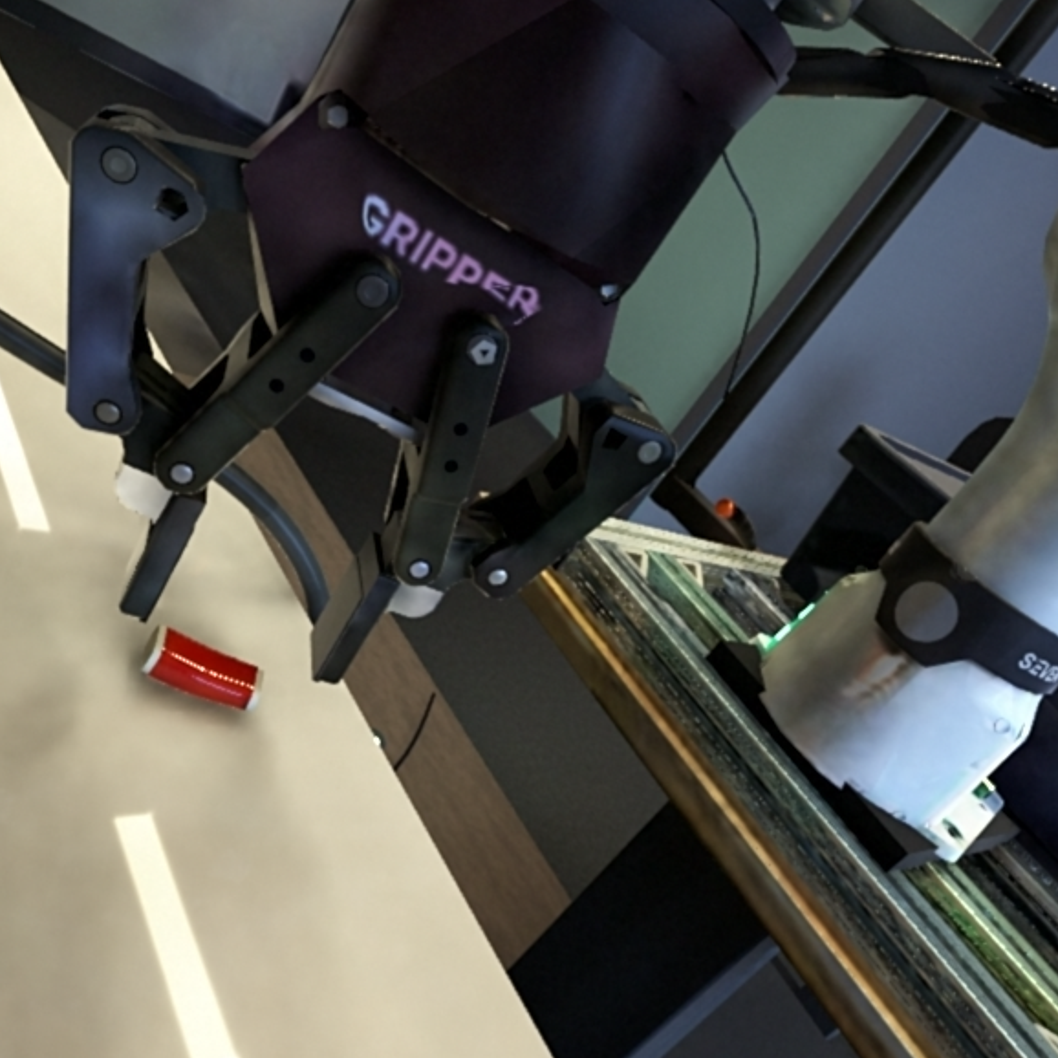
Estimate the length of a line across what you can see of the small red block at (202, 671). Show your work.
Physical span ~ 3.2 cm
Opposite edges: (145, 646), (259, 697)
Span in pixels = sqrt((259 - 145)**2 + (697 - 646)**2) = 125 px
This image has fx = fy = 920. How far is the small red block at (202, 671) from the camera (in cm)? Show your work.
Distance = focal length * physical span / span in pixels = 920 * 3.2 / 125 = 23.6 cm
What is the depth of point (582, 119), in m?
0.148
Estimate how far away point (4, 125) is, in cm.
50.7
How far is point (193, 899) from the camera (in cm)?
19.5
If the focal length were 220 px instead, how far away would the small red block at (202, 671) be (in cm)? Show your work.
Distance = focal length * physical span / span in pixels = 220 * 3.2 / 125 = 5.6 cm
